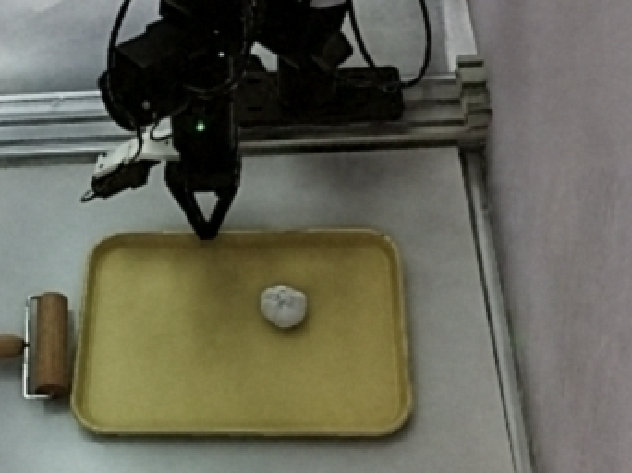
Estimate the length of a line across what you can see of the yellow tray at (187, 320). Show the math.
True span: about 30.9 cm
Opposite edges: (78, 332), (406, 332)
Span in pixels = 406 - 78 = 328 px
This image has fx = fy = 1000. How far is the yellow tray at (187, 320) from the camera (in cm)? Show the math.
Depth = focal length * true span / span in pixels = 1000 * 30.9 / 328 = 94.2 cm
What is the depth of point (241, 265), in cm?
98.8
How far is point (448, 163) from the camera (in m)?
1.04
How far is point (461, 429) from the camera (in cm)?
88.3
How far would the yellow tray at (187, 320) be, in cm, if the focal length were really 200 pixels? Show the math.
Depth = focal length * true span / span in pixels = 200 * 30.9 / 328 = 18.8 cm
